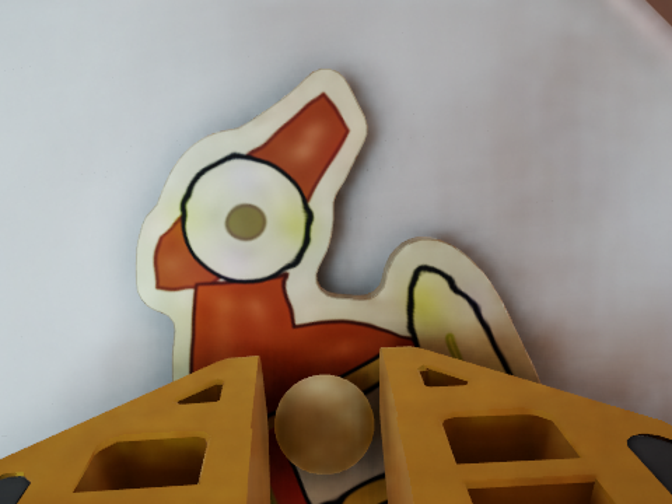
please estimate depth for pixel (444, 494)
Around 61 mm.

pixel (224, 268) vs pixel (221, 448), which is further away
Pixel (224, 268).

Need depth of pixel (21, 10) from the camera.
Around 99 mm.

